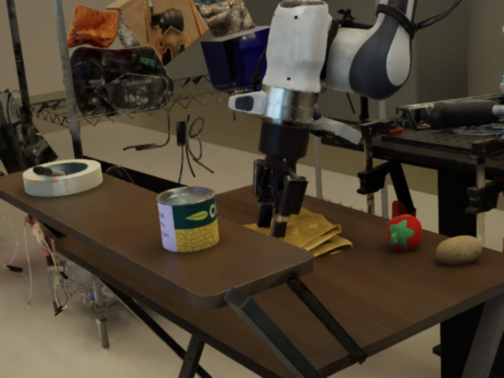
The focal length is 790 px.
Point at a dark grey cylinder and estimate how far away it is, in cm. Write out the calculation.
Pixel: (452, 110)
Edges: (465, 100), (466, 126)
Apparent span = √((466 − 465)² + (126 − 100)²) = 26 px
True span ≈ 5.2 cm
Distance = focal length × true span ÷ apparent span = 790 × 5.2 ÷ 26 = 158.0 cm
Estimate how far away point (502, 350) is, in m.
1.84
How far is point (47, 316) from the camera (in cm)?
276.0
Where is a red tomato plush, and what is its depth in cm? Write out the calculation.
Pixel: (401, 232)
Edges: (401, 215), (407, 249)
Apparent span = √((407 − 401)² + (249 − 215)²) = 35 px
True span ≈ 5.1 cm
Distance = focal length × true span ÷ apparent span = 790 × 5.1 ÷ 35 = 115.1 cm
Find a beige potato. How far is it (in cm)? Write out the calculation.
Pixel: (462, 247)
Edges: (436, 253), (481, 246)
Apparent span = √((481 − 436)² + (253 − 246)²) = 46 px
True span ≈ 6.4 cm
Distance = focal length × true span ÷ apparent span = 790 × 6.4 ÷ 46 = 109.9 cm
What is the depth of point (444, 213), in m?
1.51
